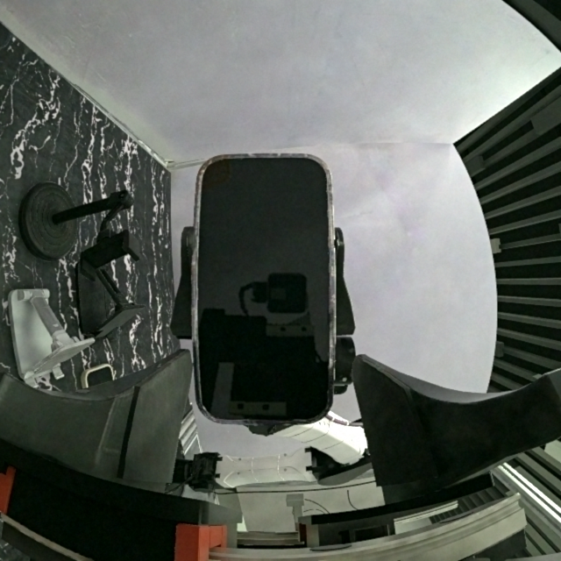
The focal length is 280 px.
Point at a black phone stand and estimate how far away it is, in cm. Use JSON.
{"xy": [103, 325], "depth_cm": 35.8}
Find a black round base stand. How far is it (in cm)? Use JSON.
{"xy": [57, 231], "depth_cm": 30.4}
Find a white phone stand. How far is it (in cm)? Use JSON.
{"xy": [38, 349], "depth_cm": 25.9}
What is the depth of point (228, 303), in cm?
14.6
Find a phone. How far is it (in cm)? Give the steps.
Location: (287, 301)
Edges: (191, 289), (335, 289)
Span in the image = 335 - 191 = 144 px
Physical span: about 7.6 cm
Distance = focal length * physical span / span in the image = 280 * 7.6 / 144 = 14.8 cm
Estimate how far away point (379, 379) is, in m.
0.109
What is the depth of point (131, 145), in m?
0.536
